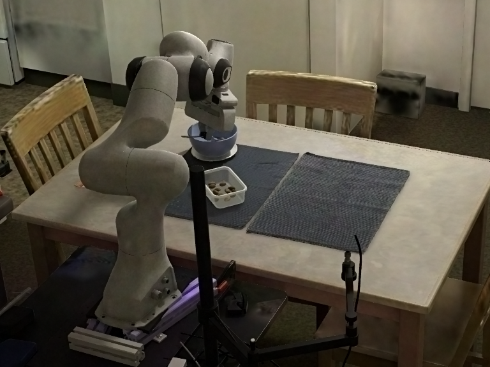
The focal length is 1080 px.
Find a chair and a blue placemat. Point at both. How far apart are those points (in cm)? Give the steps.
Chair: pixel (276, 88), depth ≈ 345.4 cm
Blue placemat: pixel (367, 192), depth ≈ 303.0 cm
Offset across the image ≈ 40.8 cm
Depth offset = 345.4 - 303.0 = 42.4 cm
Straight-line distance = √(offset across the image² + depth offset²) = √(40.8² + 42.4²) = 58.8 cm
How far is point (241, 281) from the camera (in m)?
2.731
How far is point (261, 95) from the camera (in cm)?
347.2
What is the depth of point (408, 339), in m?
2.673
